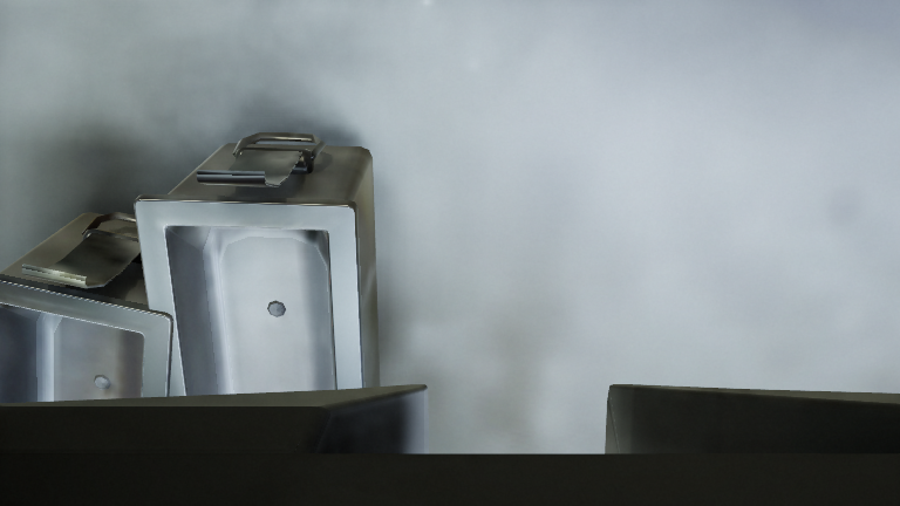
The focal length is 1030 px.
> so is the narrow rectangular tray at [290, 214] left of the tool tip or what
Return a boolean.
true
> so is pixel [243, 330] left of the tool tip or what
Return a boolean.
true
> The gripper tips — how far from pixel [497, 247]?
7.1 cm
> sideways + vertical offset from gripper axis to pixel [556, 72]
1.0 cm right, 3.8 cm up
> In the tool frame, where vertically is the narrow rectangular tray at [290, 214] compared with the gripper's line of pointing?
2.1 cm up
